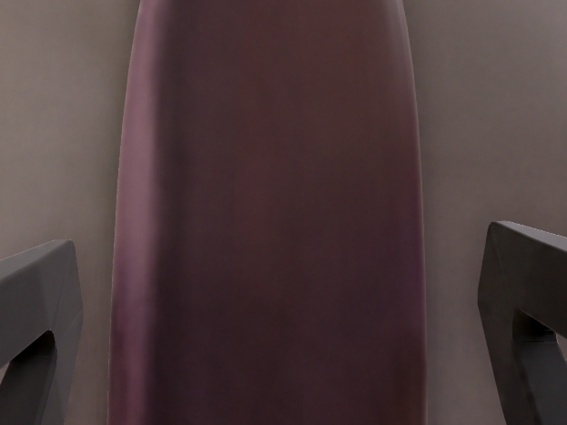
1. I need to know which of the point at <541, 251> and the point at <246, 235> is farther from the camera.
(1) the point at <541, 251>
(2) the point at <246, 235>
2
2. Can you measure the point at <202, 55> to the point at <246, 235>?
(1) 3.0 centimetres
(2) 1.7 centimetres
1
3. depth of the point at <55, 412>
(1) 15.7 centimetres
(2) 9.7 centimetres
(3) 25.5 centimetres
2
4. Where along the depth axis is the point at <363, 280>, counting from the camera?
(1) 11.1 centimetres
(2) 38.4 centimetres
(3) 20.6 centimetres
1
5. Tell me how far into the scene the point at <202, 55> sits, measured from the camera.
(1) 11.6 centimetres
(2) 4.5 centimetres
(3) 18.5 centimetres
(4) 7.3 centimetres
1
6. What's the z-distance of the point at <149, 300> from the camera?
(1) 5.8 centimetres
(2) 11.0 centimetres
2
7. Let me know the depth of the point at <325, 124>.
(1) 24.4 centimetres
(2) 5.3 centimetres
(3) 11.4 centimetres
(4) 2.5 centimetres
3
